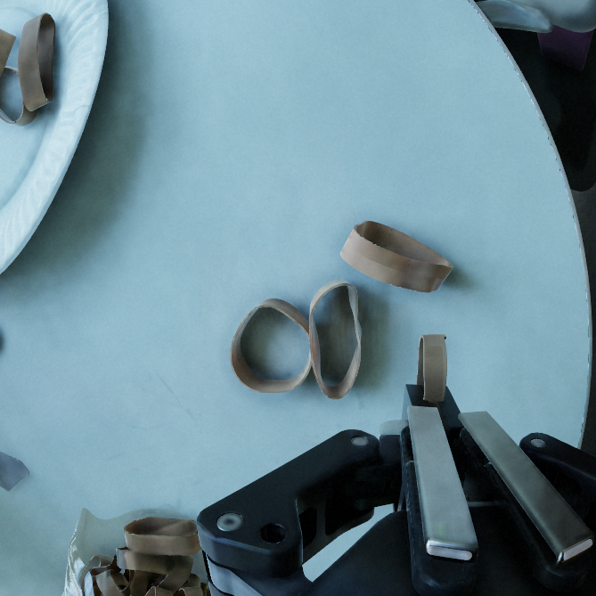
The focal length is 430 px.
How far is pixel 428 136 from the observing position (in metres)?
0.178

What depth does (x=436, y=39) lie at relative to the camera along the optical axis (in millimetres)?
166

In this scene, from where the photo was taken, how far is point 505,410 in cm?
20.0

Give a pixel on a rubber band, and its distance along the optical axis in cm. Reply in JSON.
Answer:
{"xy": [428, 358], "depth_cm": 14.2}

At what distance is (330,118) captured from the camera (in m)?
0.182

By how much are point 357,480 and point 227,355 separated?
0.117 meters

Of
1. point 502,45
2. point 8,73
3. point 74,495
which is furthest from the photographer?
point 74,495

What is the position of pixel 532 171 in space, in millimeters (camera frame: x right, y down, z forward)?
(106, -62, 173)

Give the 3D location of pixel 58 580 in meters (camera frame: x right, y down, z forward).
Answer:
(-0.230, 0.244, 0.289)

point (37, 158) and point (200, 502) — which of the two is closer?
point (37, 158)

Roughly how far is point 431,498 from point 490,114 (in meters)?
0.168

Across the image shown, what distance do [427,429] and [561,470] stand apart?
0.043 m

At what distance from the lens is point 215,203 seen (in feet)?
0.648

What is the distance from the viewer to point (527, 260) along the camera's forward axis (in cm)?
18.3

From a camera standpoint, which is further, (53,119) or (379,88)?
(53,119)

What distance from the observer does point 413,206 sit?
18.6 cm

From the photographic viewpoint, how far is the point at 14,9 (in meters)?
0.183

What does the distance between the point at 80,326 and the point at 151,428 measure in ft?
0.231
